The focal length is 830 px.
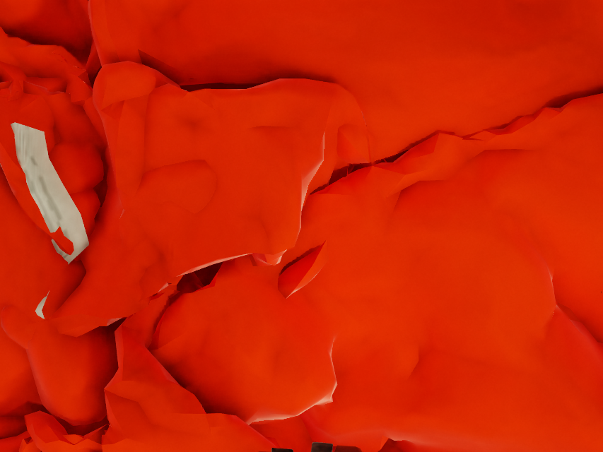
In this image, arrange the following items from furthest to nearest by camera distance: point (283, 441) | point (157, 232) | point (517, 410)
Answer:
1. point (283, 441)
2. point (517, 410)
3. point (157, 232)

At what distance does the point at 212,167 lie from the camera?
0.368 ft

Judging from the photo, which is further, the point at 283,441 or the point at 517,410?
the point at 283,441

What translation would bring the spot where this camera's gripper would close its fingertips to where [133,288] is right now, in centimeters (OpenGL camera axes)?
(-2.4, 2.3, -1.5)

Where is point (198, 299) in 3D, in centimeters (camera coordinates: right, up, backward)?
(-1.5, -1.1, -12.2)

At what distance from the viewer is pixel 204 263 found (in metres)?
0.11

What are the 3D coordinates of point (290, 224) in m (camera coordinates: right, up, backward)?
(-0.001, 0.000, -0.109)

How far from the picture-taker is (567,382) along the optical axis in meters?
0.13

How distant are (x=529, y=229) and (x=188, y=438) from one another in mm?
63

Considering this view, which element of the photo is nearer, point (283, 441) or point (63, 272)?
point (63, 272)

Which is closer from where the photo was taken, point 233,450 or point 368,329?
point 233,450

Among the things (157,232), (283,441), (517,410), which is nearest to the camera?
(157,232)

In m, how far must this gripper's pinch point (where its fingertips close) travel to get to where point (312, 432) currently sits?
0.06

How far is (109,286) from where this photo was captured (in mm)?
114

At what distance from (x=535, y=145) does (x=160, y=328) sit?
0.07 metres

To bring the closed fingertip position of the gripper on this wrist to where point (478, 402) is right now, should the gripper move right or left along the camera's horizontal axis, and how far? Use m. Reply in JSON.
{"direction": "right", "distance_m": 0.028}

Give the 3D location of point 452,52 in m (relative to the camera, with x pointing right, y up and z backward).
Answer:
(0.022, 0.026, -0.122)

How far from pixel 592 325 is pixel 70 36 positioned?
101 millimetres

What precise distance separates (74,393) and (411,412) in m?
0.06

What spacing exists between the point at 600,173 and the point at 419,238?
0.103 feet

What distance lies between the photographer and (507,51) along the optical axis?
0.400 ft

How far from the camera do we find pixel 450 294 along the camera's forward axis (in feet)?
0.43

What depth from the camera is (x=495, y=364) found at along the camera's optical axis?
0.438ft

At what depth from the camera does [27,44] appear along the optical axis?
120mm

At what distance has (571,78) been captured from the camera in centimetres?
12.7
